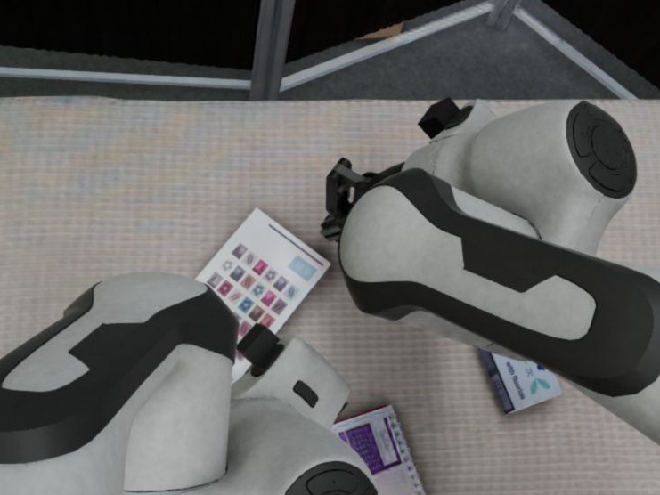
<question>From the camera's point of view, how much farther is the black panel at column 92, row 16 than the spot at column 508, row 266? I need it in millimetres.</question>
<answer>about 986 millimeters</answer>
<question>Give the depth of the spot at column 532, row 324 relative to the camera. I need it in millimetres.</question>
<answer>about 449 millimeters</answer>
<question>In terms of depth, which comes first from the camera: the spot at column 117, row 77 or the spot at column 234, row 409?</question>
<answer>the spot at column 234, row 409</answer>
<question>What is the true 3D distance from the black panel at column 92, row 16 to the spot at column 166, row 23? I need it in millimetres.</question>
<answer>about 120 millimeters</answer>
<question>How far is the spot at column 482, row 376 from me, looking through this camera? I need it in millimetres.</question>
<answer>about 876 millimeters</answer>
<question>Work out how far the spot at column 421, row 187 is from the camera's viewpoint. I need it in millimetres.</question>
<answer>about 548 millimeters</answer>
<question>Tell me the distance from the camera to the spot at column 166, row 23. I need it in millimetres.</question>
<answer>about 1479 millimeters</answer>
